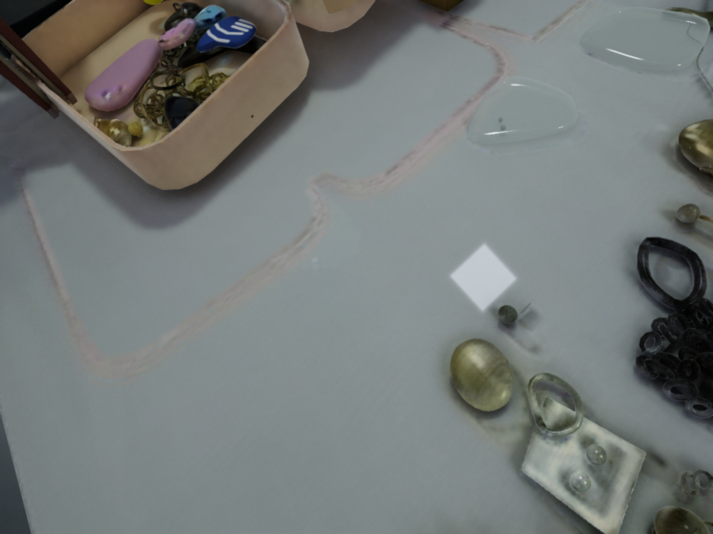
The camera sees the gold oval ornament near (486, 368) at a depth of 13.0 cm.
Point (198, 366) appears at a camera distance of 15.6 cm.
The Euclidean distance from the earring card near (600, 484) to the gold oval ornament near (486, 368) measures 4.1 cm.
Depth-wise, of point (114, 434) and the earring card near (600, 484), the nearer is the earring card near (600, 484).
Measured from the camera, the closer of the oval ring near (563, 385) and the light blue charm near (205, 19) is the oval ring.
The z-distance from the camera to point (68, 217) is 21.3 cm.
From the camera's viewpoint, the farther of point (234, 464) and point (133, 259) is point (133, 259).
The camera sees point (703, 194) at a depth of 15.3 cm.
